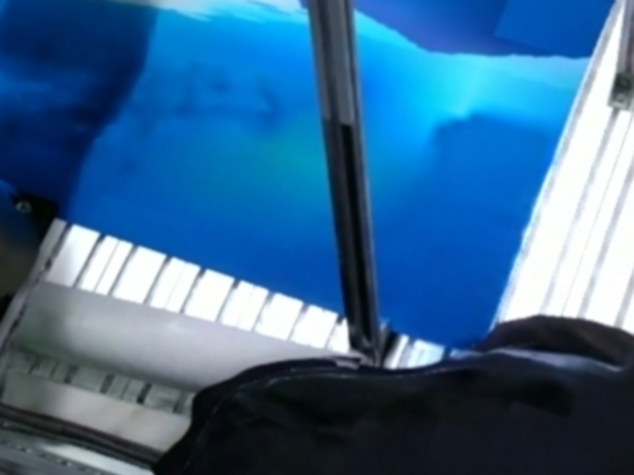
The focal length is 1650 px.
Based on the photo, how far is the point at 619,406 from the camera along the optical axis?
180.4cm

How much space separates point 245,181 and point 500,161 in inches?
12.45

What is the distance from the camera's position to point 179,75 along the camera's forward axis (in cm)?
213.7

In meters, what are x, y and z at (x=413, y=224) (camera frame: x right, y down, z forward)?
(0.117, -0.016, 1.999)

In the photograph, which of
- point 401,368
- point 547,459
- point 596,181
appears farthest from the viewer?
point 596,181

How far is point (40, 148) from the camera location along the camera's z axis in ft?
6.885

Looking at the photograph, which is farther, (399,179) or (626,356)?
(399,179)

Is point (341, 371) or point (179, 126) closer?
point (341, 371)

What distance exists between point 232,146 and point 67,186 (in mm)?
210

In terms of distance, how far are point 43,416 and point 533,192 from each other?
0.644 meters

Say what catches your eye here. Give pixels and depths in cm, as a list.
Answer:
- rolled white sheet (139,348): 188.7 cm
- black cloth jacket (595,421): 179.2 cm
- flat off-white strip (50,398): 191.4 cm

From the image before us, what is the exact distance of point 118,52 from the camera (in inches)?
85.15

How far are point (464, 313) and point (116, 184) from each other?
0.466 metres

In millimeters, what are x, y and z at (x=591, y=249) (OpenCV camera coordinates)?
(331, 14, 1968)

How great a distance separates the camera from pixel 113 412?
1.898 metres

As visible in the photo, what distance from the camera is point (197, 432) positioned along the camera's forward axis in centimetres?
183.2

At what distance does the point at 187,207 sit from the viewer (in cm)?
203.8

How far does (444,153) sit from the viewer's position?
2.048 m
